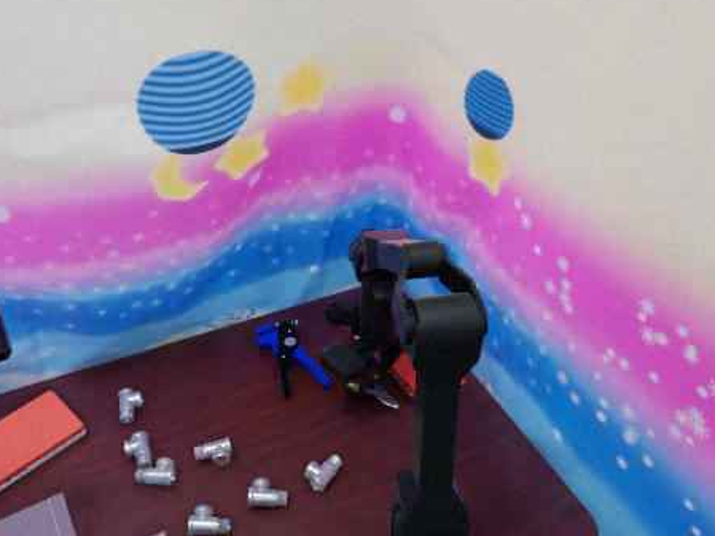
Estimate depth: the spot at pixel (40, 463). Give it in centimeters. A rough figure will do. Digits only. 92
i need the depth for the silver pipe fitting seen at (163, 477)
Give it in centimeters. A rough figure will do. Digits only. 89
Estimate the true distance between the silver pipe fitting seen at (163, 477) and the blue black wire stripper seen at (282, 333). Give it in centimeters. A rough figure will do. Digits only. 33
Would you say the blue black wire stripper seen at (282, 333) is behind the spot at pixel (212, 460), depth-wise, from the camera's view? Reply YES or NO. YES.
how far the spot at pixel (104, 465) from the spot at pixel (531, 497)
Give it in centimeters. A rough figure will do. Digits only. 62
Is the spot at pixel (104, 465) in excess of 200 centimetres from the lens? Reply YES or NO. NO.
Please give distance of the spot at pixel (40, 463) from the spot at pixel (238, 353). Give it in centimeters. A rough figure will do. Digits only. 35
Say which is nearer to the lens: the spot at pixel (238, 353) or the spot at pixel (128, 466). spot at pixel (128, 466)
